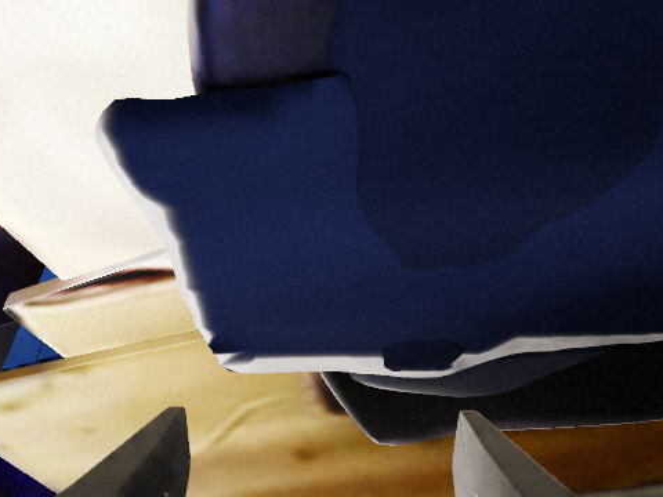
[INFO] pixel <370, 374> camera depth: 37.4 centimetres
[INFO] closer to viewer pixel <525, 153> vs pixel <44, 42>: pixel <525, 153>
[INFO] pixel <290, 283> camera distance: 30.5 centimetres
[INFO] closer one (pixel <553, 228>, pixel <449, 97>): pixel <449, 97>
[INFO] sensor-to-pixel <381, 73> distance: 21.8 centimetres
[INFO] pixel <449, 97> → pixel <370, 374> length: 20.0 centimetres
